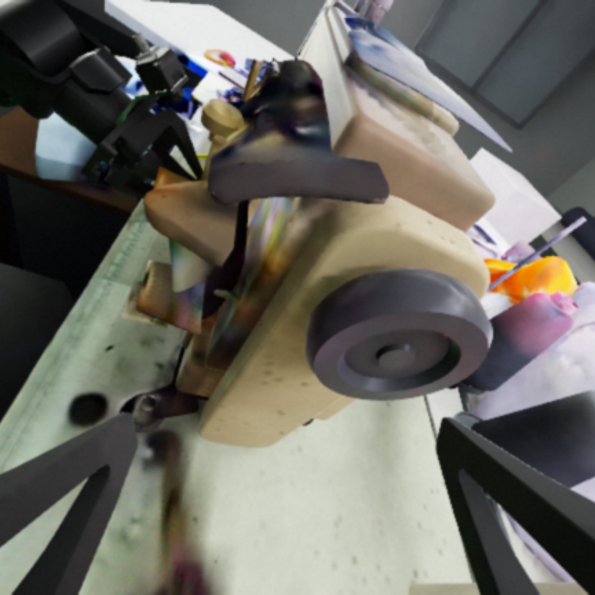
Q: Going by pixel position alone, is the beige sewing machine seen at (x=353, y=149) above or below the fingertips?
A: Above.
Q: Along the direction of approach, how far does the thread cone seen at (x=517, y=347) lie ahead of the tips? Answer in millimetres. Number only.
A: 239
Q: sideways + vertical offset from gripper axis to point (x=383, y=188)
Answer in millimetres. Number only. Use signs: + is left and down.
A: [-40, -71]
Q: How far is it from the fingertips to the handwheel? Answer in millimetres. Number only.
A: 67
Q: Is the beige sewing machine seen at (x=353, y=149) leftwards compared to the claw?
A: No.
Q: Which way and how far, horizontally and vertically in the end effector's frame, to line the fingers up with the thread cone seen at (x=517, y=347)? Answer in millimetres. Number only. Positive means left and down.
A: [-251, 115]
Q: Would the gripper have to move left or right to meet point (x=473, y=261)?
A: right
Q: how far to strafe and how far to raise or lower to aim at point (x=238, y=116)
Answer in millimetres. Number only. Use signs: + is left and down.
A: [34, -107]
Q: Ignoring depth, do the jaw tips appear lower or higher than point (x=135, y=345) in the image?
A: Lower.
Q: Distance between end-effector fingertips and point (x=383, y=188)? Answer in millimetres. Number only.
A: 106
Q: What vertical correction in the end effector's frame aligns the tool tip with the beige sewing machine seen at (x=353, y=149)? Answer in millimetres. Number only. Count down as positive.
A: -87
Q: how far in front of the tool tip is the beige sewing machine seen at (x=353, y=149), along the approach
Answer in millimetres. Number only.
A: 83
